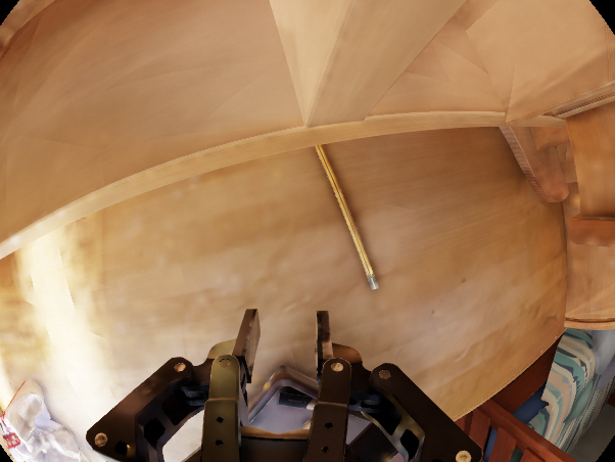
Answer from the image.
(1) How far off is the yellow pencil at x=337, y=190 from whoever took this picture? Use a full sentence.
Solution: The yellow pencil at x=337, y=190 has a depth from the camera of 9 inches.
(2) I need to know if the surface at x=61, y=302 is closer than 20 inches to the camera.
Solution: yes
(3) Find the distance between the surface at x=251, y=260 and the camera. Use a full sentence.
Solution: From the lens, the surface at x=251, y=260 is about 9 inches away.
